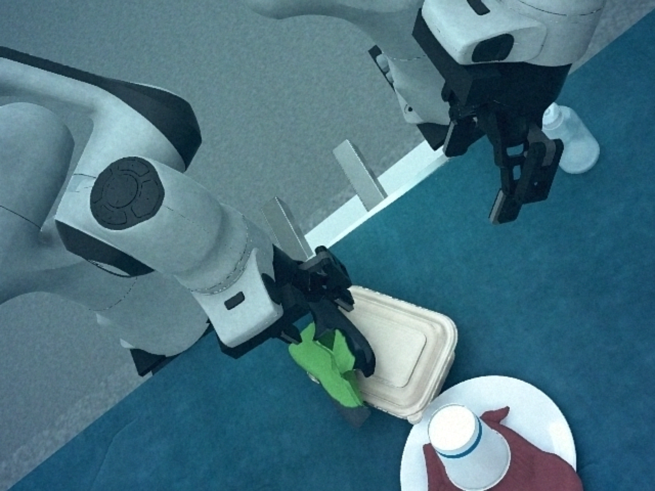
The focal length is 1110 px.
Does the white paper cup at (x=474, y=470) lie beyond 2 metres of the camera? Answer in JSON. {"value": false}
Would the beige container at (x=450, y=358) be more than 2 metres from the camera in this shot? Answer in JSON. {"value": false}
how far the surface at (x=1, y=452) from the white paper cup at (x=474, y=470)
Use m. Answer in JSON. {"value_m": 1.83}
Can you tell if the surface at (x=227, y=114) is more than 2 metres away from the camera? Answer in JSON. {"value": true}
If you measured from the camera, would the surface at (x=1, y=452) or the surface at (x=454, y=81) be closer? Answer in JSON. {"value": "surface at (x=454, y=81)"}
